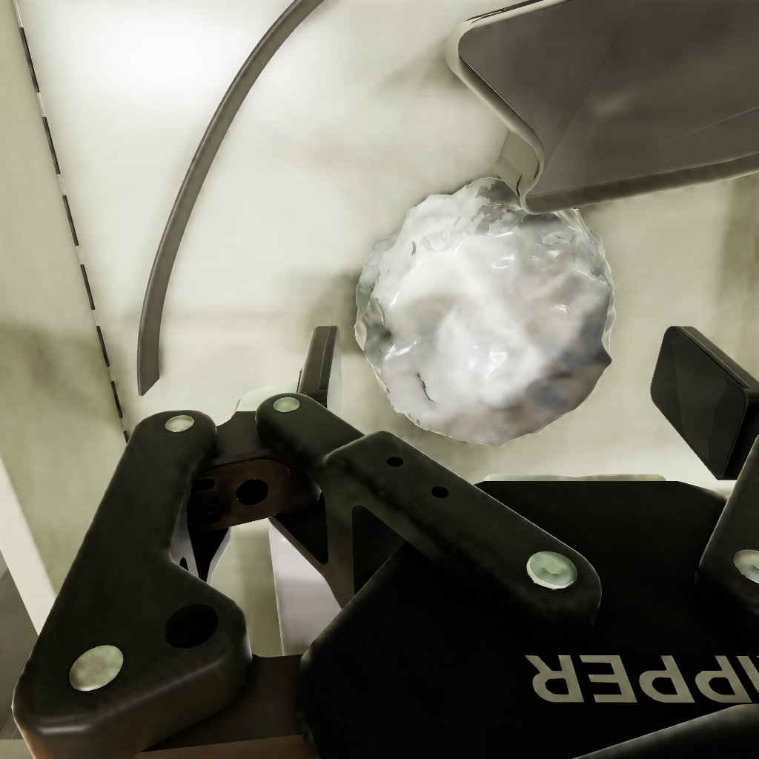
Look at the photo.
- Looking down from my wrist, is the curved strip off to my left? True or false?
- true
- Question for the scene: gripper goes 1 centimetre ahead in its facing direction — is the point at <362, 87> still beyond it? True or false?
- true
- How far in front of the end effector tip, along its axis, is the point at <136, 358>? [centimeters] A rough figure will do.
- approx. 2 centimetres
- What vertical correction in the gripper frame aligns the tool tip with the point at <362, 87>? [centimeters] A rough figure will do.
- up 6 centimetres
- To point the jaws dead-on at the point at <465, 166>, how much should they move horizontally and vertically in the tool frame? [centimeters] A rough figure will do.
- left 1 centimetre / up 4 centimetres
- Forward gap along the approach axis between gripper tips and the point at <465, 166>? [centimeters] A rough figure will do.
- approx. 2 centimetres
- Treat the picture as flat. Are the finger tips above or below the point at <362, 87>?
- below
